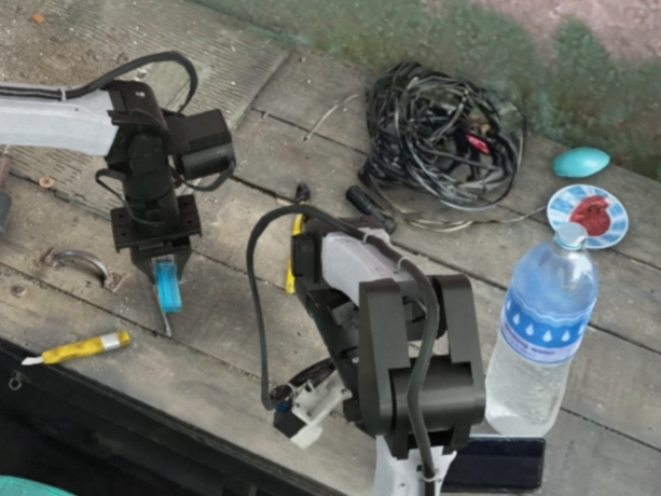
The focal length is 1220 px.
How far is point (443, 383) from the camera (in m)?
0.984
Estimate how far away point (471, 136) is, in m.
1.677
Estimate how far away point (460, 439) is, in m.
1.006
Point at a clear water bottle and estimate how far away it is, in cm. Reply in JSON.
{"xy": [567, 292], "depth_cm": 123.6}
